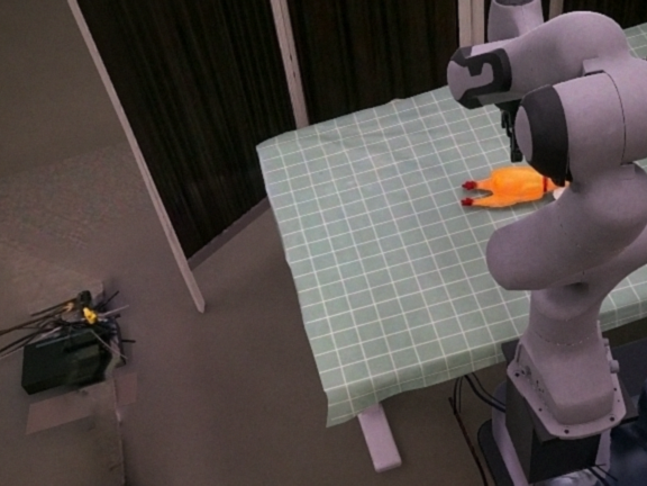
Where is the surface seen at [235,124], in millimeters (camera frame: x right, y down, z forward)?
(-237, -318, 2424)

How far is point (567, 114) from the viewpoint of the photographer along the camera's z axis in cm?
103.4

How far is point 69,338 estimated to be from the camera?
265.9cm

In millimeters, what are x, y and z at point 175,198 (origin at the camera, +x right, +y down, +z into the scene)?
(-396, -119, 2421)

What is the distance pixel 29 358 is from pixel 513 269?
1761mm

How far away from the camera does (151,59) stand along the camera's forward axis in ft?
6.942

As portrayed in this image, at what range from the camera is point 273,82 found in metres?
2.440

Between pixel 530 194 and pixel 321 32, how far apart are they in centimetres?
79.6

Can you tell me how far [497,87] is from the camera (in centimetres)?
127.8

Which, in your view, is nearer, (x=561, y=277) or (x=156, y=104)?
(x=561, y=277)

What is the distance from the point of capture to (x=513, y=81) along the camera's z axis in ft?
4.097

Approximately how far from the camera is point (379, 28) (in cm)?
229.7

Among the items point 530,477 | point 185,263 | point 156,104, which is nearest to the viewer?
point 530,477

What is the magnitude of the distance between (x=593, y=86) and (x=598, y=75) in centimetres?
2.4

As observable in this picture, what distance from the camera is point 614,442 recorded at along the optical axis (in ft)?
5.722

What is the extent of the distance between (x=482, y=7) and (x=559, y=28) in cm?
113.6

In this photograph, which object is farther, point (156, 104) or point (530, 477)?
point (156, 104)

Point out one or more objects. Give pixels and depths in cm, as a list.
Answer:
- black box [79, 349]: 263.0 cm
- orange rubber chicken [510, 189]: 183.7 cm
